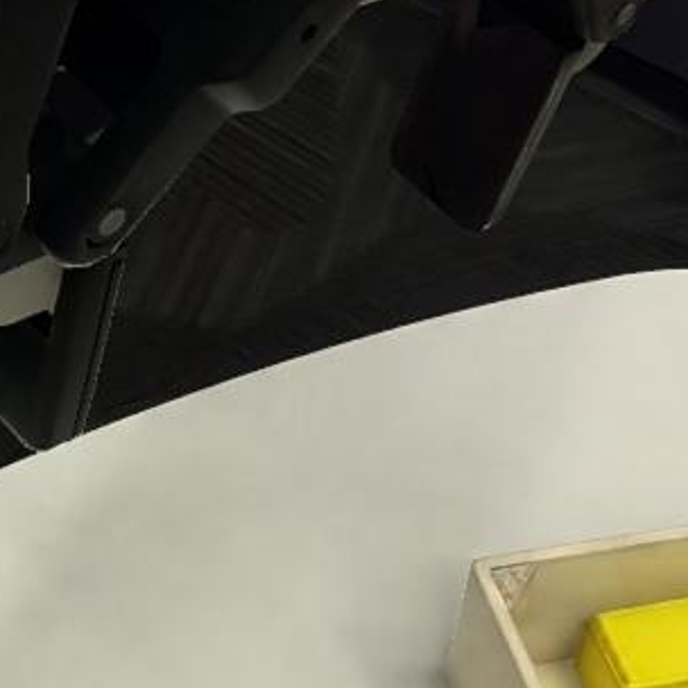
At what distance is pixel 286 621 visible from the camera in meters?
0.52

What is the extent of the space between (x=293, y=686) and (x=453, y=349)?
174 millimetres

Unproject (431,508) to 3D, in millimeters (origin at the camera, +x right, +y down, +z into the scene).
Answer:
(31, 59, 565)

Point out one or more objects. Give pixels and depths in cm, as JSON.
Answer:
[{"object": "yellow block", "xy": [625, 664], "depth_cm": 48.4}]

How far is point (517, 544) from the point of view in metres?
0.56

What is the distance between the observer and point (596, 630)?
0.49 metres

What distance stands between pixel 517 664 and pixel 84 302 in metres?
0.29

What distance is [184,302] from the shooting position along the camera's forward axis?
1.73 meters

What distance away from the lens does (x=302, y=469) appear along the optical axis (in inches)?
22.55

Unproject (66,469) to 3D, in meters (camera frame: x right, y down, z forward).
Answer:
(-0.101, 0.046, 0.563)

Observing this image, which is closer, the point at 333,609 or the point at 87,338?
the point at 87,338

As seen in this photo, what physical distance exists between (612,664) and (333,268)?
4.355 feet

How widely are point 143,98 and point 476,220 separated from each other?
0.341 ft

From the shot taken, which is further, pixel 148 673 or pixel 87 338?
pixel 148 673

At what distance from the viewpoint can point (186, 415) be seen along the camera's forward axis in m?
0.59

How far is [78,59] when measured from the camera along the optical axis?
17.6 centimetres

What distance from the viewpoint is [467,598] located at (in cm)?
47.7
